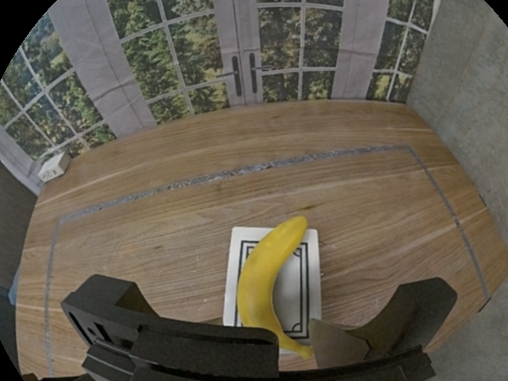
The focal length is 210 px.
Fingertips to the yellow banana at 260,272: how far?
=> approximately 7.1 cm
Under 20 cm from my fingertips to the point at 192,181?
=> nope
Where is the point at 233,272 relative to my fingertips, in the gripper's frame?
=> 4.0 cm left; 2.3 cm down; 10.0 cm forward
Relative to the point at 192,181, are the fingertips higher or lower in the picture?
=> lower
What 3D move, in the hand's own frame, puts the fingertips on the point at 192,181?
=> 15.9 cm left; 5.2 cm up; 31.1 cm forward
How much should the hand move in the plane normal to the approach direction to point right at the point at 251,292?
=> 1.5 cm left; 1.5 cm down
